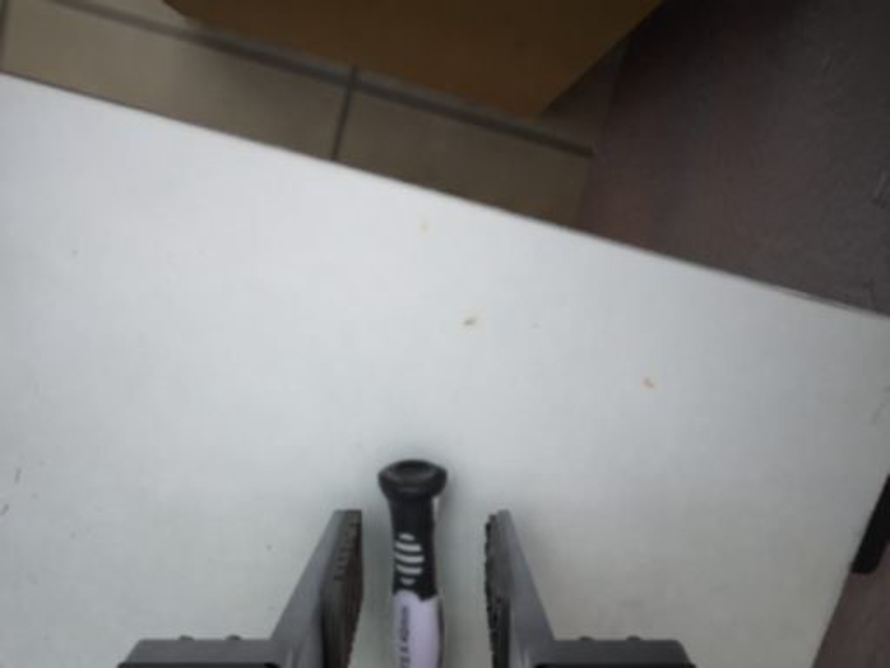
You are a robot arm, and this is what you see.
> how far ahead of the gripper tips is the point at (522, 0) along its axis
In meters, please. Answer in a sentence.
The gripper's remaining advance to be level with the point at (522, 0) is 0.287 m.
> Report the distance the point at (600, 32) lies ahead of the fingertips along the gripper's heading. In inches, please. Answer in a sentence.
The forward offset of the point at (600, 32) from the gripper's fingertips along the gripper's pointing direction is 11.9 in.
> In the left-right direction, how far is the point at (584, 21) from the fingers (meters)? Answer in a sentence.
Taken left-right from the claw, the point at (584, 21) is located 0.092 m right.
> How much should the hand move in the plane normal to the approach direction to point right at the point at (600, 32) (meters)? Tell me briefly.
You'd move 0.104 m right and 0.194 m up.
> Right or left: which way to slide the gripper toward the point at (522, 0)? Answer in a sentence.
Relative to the end effector, the point at (522, 0) falls on the right.
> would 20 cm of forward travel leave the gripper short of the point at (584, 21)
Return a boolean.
True
